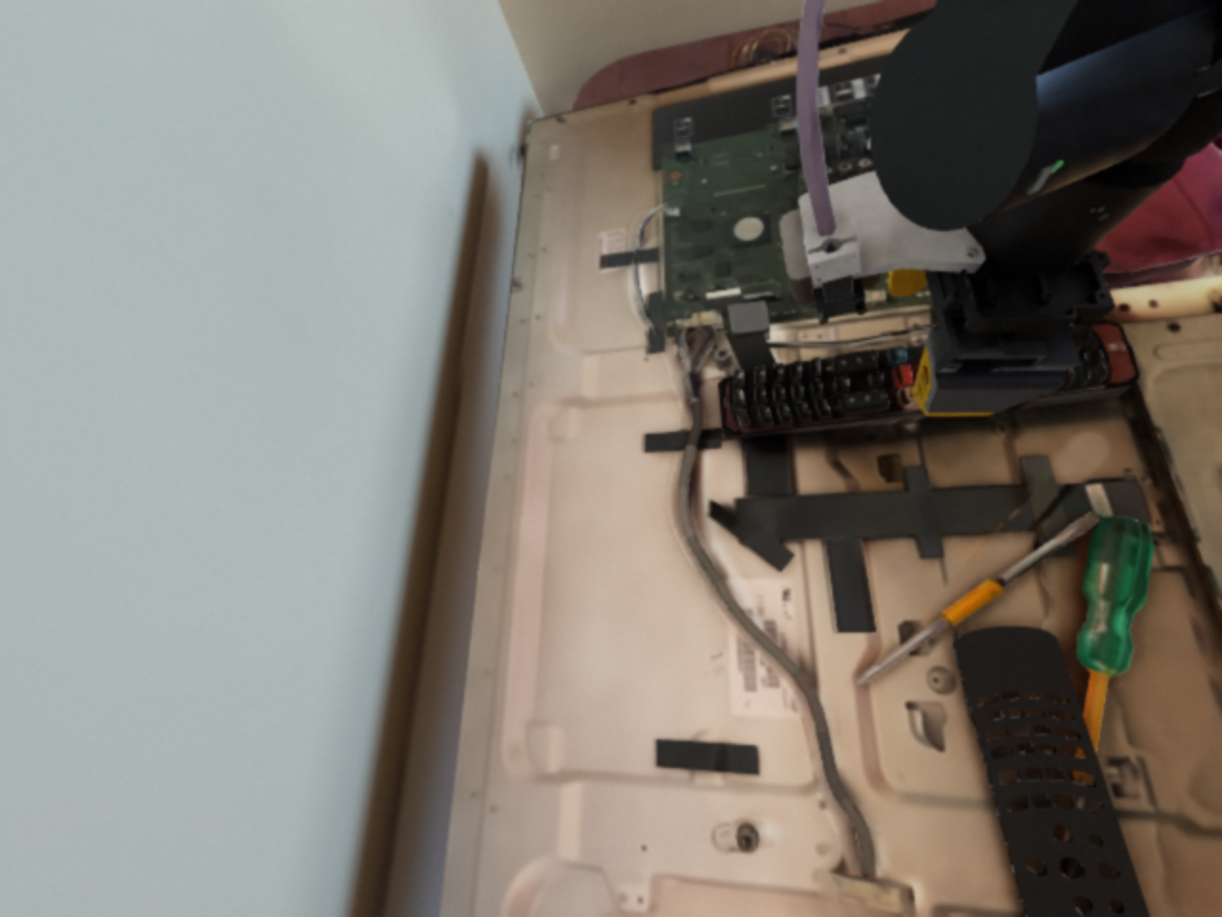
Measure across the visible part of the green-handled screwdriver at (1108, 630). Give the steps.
Real span ≈ 12.1 cm
Edge pixels: (1092, 741), (1125, 515)
Span in pixels = sqrt((1125 - 1092)^2 + (741 - 515)^2) = 228 px
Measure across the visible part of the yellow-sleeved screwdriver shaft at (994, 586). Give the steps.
Real span ≈ 16.8 cm
Edge pixels: (857, 678), (1098, 517)
Span in pixels = sqrt((1098 - 857)^2 + (678 - 517)^2) = 290 px
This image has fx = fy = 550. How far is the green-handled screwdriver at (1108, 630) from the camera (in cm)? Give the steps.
Distance = focal length * real span / span in pixels = 550 * 12.1 / 228 = 29.2 cm
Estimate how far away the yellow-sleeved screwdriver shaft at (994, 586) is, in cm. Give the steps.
Distance = focal length * real span / span in pixels = 550 * 16.8 / 290 = 31.9 cm
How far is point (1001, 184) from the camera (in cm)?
14.9
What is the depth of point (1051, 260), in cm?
22.9
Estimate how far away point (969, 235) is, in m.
0.239
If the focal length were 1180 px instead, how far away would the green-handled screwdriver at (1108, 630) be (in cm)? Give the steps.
Distance = focal length * real span / span in pixels = 1180 * 12.1 / 228 = 62.6 cm
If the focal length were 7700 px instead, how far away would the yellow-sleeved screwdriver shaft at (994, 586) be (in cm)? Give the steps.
Distance = focal length * real span / span in pixels = 7700 * 16.8 / 290 = 446.1 cm
